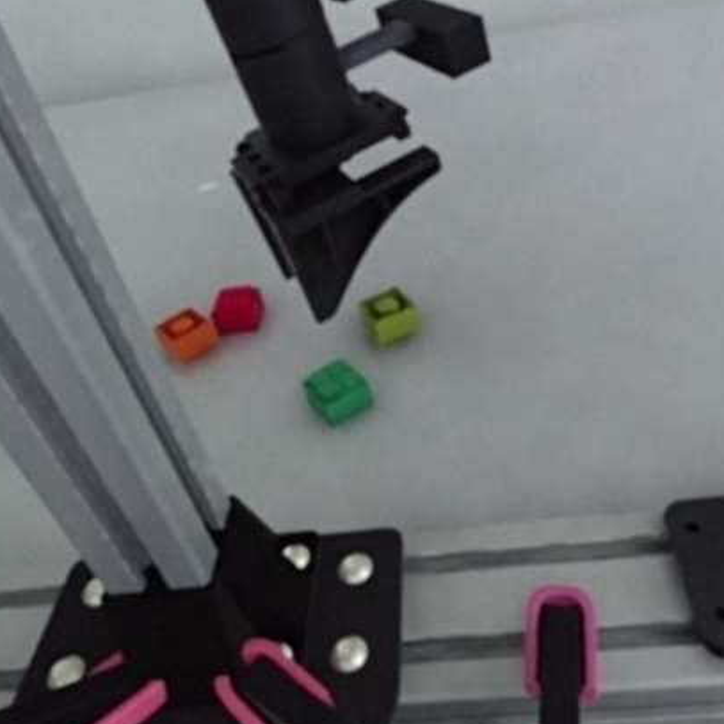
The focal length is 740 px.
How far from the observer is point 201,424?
0.497m

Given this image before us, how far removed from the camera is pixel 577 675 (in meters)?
0.251

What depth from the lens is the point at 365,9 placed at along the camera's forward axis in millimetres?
1031

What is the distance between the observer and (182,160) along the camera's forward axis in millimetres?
870

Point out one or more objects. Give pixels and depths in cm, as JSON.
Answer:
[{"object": "lime green toy brick", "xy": [401, 321], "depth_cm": 51.0}, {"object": "orange toy brick", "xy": [189, 328], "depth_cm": 54.8}, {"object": "red toy brick", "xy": [242, 303], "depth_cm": 55.6}]

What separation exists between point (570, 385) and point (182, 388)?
0.266 metres

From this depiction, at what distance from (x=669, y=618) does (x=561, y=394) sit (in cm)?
18.3

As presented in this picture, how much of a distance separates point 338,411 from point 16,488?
8.30 inches

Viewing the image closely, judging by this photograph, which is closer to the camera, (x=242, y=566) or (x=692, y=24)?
(x=242, y=566)

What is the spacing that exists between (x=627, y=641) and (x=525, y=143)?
55.0cm

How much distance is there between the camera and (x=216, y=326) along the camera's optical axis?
56.6 cm

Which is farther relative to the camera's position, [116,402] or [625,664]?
[625,664]

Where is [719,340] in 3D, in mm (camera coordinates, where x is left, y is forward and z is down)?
(-225, 454, -13)

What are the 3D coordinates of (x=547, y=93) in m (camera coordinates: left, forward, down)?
(-0.208, 0.818, -0.301)

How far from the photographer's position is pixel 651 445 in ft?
1.319

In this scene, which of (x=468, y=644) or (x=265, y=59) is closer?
(x=468, y=644)

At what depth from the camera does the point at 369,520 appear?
1.328 ft

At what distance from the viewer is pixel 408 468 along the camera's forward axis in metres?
0.427
